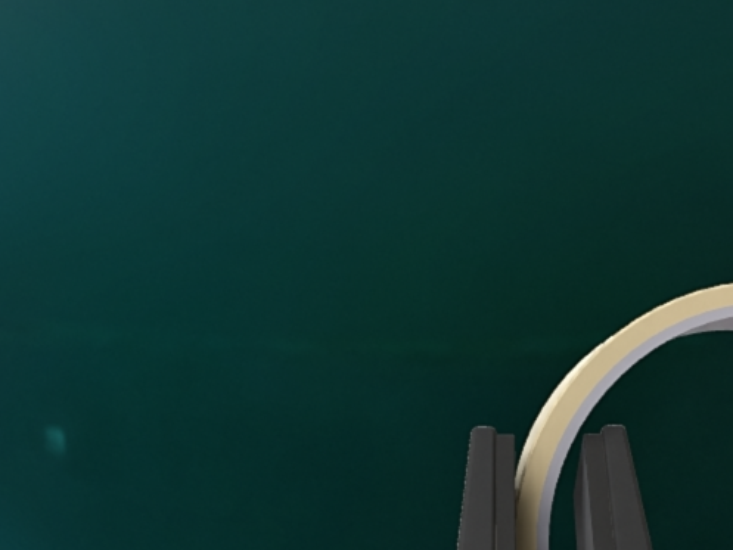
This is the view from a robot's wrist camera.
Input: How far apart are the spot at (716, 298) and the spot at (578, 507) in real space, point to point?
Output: 0.045 m
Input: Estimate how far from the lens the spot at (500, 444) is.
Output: 0.112 m
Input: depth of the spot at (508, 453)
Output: 0.110 m
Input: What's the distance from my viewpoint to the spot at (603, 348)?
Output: 0.113 m
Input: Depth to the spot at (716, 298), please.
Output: 0.110 m
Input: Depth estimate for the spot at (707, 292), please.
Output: 0.111 m
